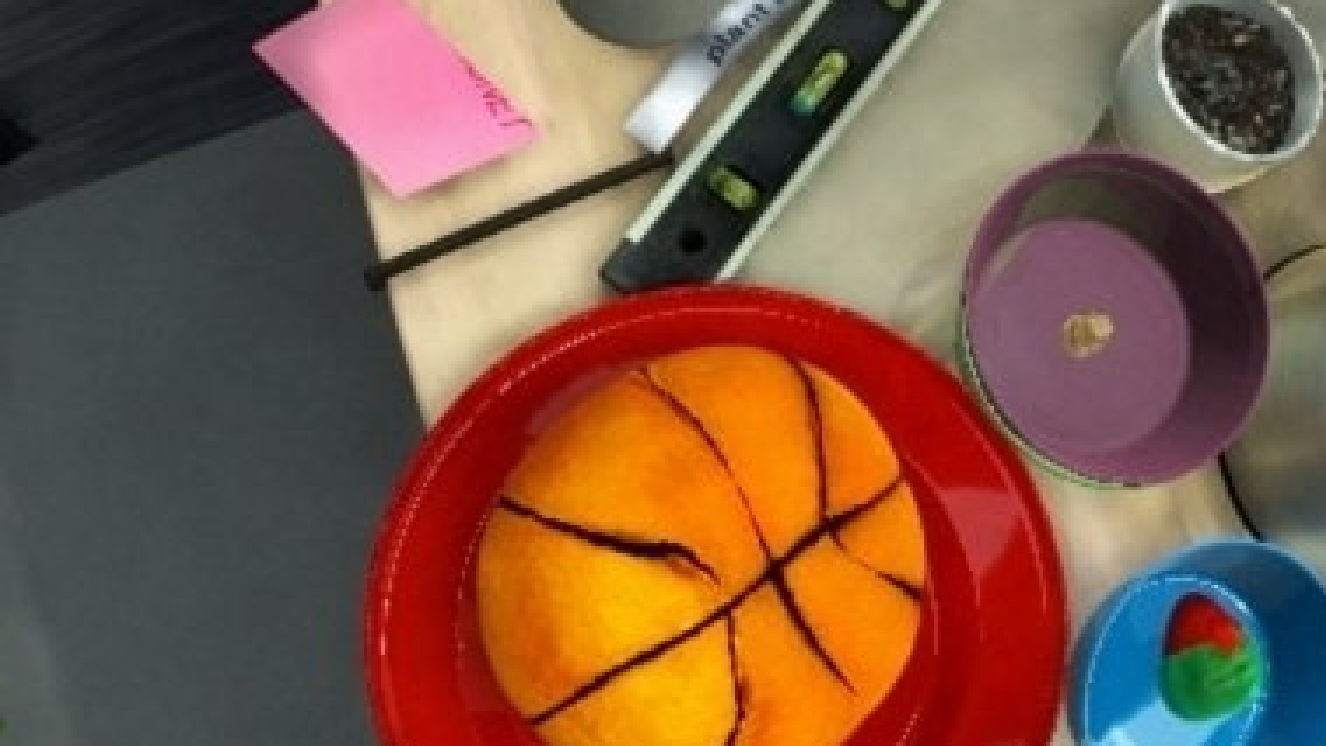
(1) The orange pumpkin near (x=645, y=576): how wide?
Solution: 14.2 cm
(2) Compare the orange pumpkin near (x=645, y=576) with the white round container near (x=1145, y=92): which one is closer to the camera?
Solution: the orange pumpkin
